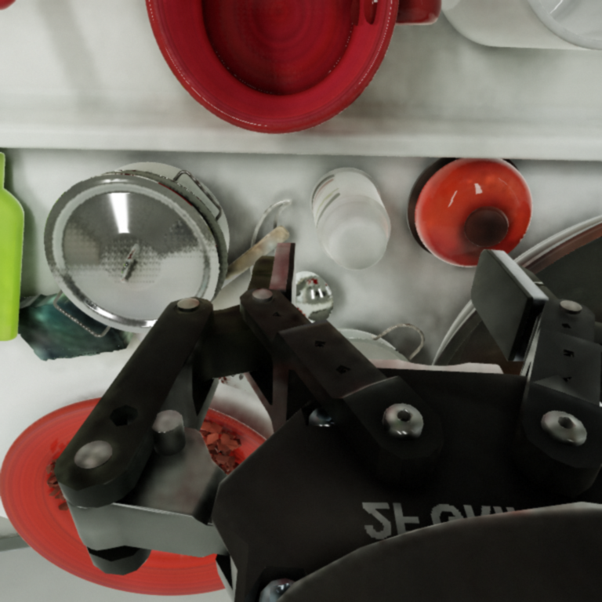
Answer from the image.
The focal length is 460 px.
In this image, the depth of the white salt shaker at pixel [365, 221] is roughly 21.9 centimetres.
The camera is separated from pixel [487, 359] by 34.3 centimetres.
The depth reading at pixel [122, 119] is 24.0 centimetres.
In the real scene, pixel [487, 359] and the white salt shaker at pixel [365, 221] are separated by 18.5 centimetres, point to point.
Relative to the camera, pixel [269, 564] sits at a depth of 6.1 centimetres.
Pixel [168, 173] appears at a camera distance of 25.6 centimetres.
